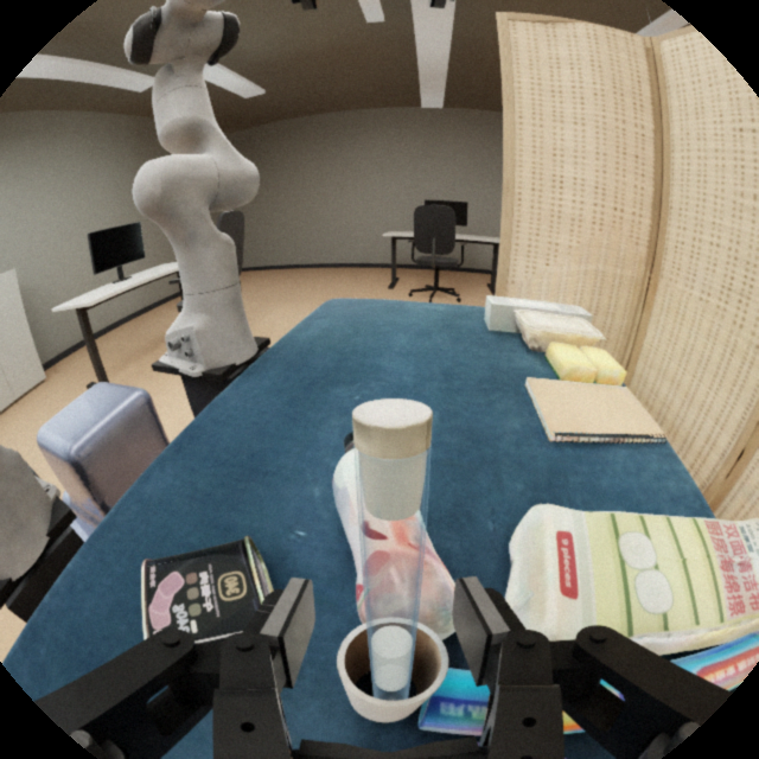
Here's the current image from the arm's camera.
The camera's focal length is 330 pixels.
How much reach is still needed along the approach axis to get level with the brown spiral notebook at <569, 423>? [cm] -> Looks like 28.9 cm.
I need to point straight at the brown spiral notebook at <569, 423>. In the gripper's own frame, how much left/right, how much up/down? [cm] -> It's 25.6 cm to the right and 4.6 cm up.
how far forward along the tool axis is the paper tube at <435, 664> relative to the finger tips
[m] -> Still 0.020 m.
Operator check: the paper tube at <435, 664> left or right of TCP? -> The answer is right.
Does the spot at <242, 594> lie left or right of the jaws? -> Confirmed: left.
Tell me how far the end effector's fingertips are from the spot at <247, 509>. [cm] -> Around 24.0 cm to the spot at <247, 509>.
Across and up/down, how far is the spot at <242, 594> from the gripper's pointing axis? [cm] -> Aligning the claw with the spot at <242, 594> in the end effector's frame takes 9.1 cm to the left and 5.3 cm down.
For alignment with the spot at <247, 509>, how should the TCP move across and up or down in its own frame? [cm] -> To center the spot at <247, 509> on the tool axis, the gripper moves 13.3 cm to the left and 3.1 cm down.
